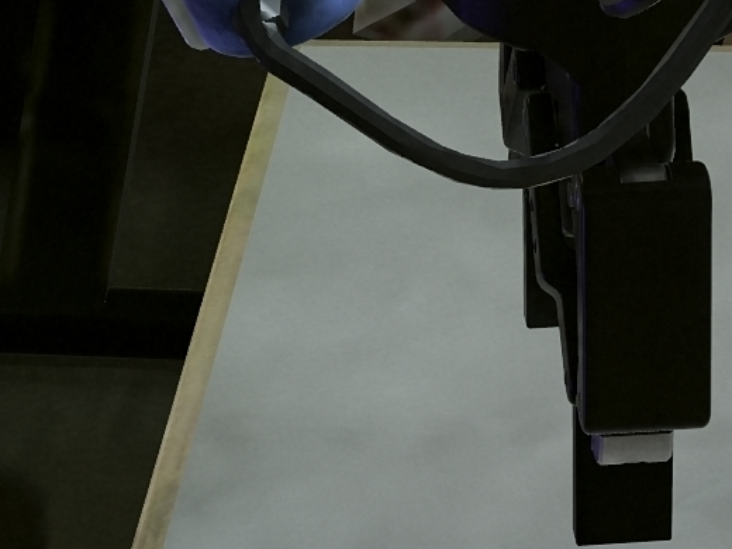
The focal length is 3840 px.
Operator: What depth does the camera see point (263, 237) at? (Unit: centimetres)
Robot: 137 cm
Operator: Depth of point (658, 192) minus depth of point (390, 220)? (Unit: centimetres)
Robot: -59 cm
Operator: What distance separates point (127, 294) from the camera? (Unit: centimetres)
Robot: 272 cm
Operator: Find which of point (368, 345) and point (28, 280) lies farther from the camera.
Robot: point (28, 280)
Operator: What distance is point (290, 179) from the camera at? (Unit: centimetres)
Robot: 140 cm
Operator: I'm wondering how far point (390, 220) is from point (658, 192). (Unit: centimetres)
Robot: 59 cm
